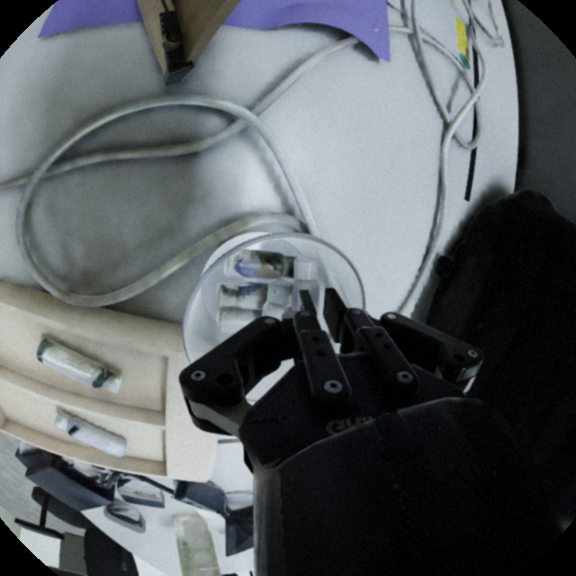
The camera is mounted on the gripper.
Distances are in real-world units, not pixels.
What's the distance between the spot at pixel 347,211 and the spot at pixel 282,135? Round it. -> 9 cm
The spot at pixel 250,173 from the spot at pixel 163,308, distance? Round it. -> 13 cm
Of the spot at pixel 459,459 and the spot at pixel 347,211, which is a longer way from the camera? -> the spot at pixel 347,211
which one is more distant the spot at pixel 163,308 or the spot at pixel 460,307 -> the spot at pixel 460,307
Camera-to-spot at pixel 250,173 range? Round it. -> 18 cm
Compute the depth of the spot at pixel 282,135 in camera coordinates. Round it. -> 17 cm
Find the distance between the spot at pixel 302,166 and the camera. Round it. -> 19 cm
